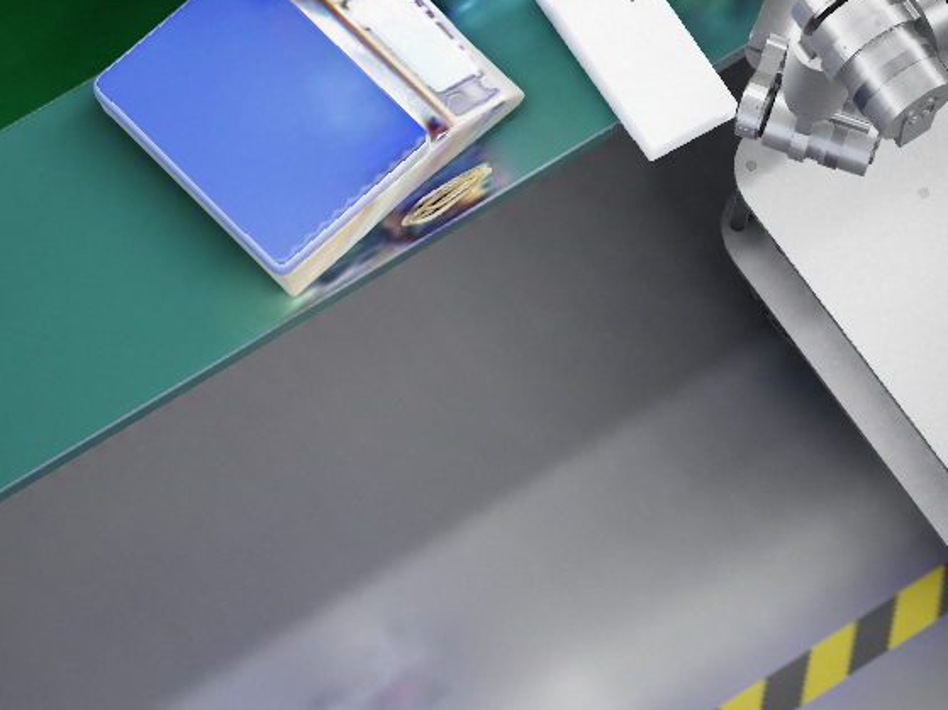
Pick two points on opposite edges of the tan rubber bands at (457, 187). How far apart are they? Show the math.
Actual span ≈ 11.2 cm
Edge pixels: (402, 225), (488, 167)
Apparent span = √((488 − 402)² + (225 − 167)²) = 104 px
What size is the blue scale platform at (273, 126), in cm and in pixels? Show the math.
Actual span ≈ 29.5 cm
Edge pixels: (165, 18), (359, 212)
Apparent span = √((359 − 165)² + (212 − 18)²) = 274 px
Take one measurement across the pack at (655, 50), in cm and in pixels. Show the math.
Actual span ≈ 11.0 cm
Edge pixels: (600, 89), (686, 30)
Apparent span = √((686 − 600)² + (89 − 30)²) = 104 px
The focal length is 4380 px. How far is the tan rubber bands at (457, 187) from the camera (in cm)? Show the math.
Distance = focal length × actual span ÷ apparent span = 4380 × 11.2 ÷ 104 = 471.7 cm
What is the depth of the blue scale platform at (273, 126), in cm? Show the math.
Distance = focal length × actual span ÷ apparent span = 4380 × 29.5 ÷ 274 = 471.6 cm
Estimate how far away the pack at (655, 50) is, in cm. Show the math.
Distance = focal length × actual span ÷ apparent span = 4380 × 11.0 ÷ 104 = 463.3 cm
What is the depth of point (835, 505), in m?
5.232
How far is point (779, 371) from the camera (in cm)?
529.9
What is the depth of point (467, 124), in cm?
452.5
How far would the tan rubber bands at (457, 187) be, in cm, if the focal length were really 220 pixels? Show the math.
Distance = focal length × actual span ÷ apparent span = 220 × 11.2 ÷ 104 = 23.7 cm
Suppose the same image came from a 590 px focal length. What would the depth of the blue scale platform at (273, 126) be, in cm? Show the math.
Distance = focal length × actual span ÷ apparent span = 590 × 29.5 ÷ 274 = 63.5 cm
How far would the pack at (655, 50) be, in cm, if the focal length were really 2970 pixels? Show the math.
Distance = focal length × actual span ÷ apparent span = 2970 × 11.0 ÷ 104 = 314.1 cm
